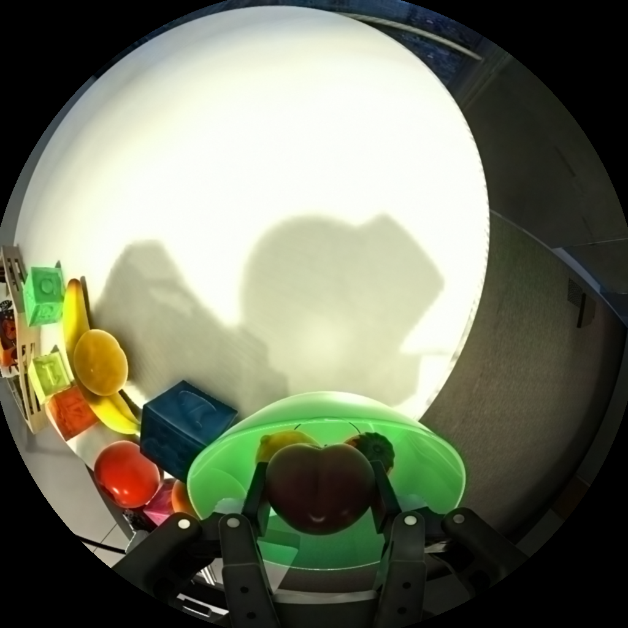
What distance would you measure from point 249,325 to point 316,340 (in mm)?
48

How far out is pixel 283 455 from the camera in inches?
3.33

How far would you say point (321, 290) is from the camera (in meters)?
0.150

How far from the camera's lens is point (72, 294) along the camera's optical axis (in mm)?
133

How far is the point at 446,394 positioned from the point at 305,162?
155.6 cm

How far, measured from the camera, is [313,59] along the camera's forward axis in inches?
5.02

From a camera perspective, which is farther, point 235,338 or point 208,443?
point 235,338

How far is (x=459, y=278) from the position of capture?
0.147 m

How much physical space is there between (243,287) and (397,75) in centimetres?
27.2

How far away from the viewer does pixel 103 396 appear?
0.138 metres

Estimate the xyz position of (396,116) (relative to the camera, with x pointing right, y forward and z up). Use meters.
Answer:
(0.073, 0.135, 0.174)

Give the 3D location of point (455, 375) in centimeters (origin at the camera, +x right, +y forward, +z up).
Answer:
(93.1, 123.2, -40.0)

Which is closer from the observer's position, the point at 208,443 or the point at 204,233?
the point at 208,443

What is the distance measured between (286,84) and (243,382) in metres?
0.274

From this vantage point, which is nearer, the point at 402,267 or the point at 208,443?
the point at 208,443

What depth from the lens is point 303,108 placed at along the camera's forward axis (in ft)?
0.447

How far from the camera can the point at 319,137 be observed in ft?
0.457
